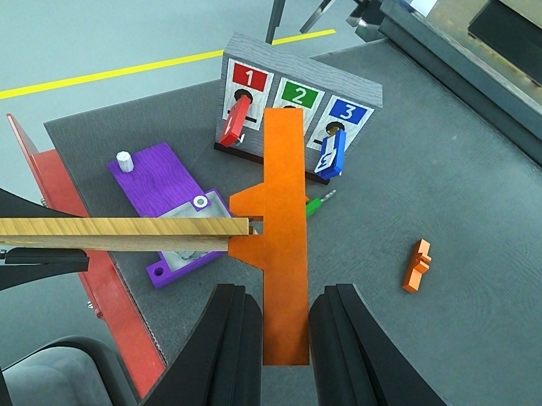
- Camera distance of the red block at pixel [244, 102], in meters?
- About 0.361 m
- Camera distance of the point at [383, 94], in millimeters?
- About 698 mm
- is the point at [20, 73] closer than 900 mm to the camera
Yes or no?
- No
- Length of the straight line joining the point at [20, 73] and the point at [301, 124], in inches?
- About 77.6 in
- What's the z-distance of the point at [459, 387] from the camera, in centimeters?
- About 38.0 cm
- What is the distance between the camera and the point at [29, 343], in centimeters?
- About 89.8 cm
